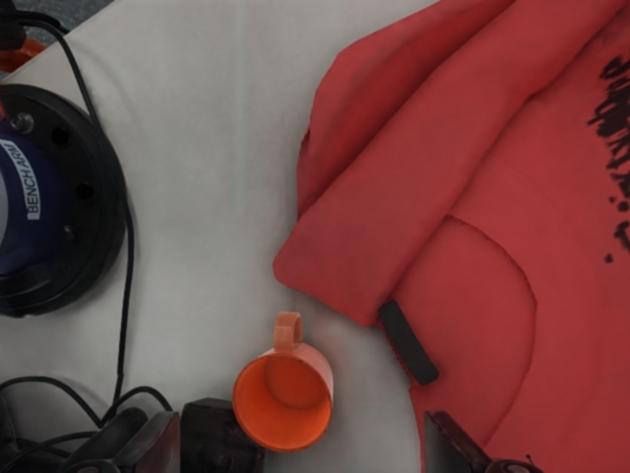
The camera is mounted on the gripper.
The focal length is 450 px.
<question>Estimate the vertical offset, in the end effector's frame, from the end-effector axis to the surface at (x=598, y=442).
A) down 4.8cm
B) up 4.8cm</question>
<answer>A)</answer>
<question>Estimate the vertical offset, in the end effector's frame, from the end-effector axis to the surface at (x=20, y=219).
A) up 7.7cm
B) down 7.7cm</question>
<answer>A)</answer>
<question>Forward gap along the tool axis between gripper tips and the orange toy cup seen at (x=286, y=405)?
A) 22.0cm
B) 15.1cm</question>
<answer>B)</answer>
<question>What direction, left or right, puts the gripper in line with the surface at (x=598, y=442)?
A) left
B) right</question>
<answer>B)</answer>
<question>distance camera the surface at (x=20, y=219)
A) 26.0cm
B) 56.2cm</question>
<answer>A)</answer>
<question>Determine the axial distance between the fingertips and the surface at (x=598, y=442).
A) 5.4cm
B) 10.8cm</question>
<answer>B)</answer>
<question>lateral offset of the orange toy cup seen at (x=286, y=405) from the end effector's fingertips.</question>
<answer>left 0.8cm</answer>
